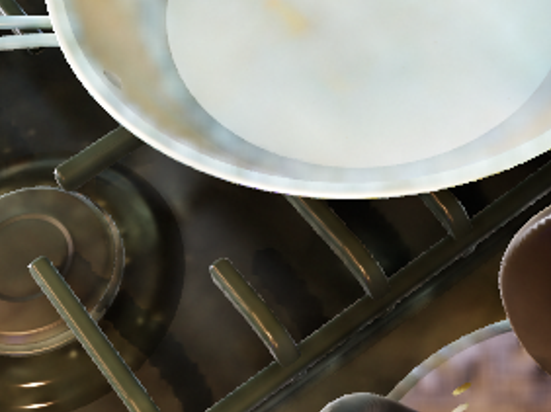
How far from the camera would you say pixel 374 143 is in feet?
1.61

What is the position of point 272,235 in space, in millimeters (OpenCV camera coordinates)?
(-1, 13, 528)

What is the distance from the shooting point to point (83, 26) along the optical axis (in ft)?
1.60

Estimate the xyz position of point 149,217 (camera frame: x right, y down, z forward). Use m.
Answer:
(-0.058, 0.005, 0.534)

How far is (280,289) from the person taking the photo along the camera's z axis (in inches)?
20.25

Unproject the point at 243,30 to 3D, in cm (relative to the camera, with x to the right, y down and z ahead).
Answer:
(-1.5, -8.0, 52.7)

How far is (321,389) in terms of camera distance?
1.506ft

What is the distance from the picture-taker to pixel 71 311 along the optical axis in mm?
469

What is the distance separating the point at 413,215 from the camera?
52.6 cm

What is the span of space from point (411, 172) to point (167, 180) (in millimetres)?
127

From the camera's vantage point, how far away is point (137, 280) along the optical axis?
0.52 meters

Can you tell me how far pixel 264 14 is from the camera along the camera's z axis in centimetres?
53.0

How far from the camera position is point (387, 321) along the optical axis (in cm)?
47.4
